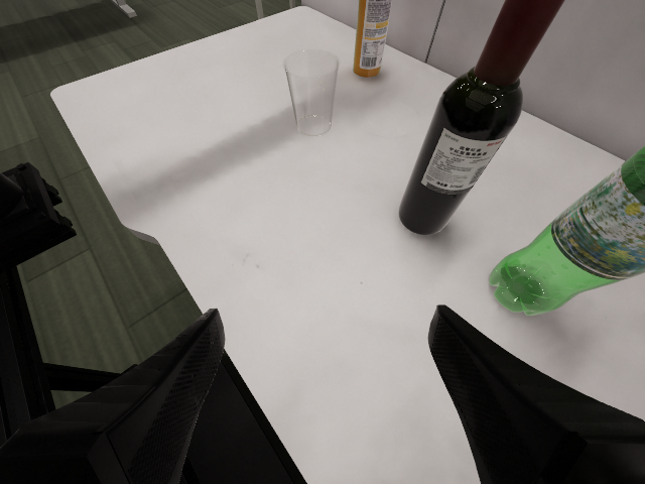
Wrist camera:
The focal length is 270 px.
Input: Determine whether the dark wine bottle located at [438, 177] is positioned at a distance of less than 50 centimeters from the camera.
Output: yep
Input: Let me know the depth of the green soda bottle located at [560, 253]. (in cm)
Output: 19.9 centimeters
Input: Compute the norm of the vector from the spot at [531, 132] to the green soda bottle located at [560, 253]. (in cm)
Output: 32.2 centimeters
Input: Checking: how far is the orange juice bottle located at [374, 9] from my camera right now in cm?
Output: 41.5 centimeters
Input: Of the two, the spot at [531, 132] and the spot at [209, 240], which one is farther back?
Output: the spot at [531, 132]
